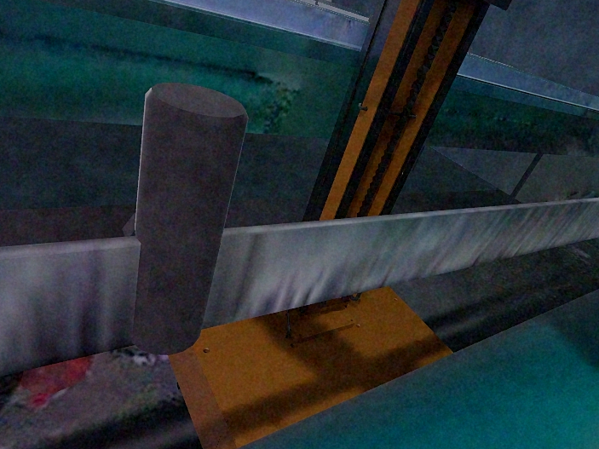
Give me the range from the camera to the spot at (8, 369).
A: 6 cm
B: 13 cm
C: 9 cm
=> C
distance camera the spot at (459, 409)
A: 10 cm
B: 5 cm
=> A
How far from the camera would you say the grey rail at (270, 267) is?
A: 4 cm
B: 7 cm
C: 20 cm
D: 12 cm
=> D
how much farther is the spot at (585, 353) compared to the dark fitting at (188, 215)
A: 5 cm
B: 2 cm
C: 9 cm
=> A
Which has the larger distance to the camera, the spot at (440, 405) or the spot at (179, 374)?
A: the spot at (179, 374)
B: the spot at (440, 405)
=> A
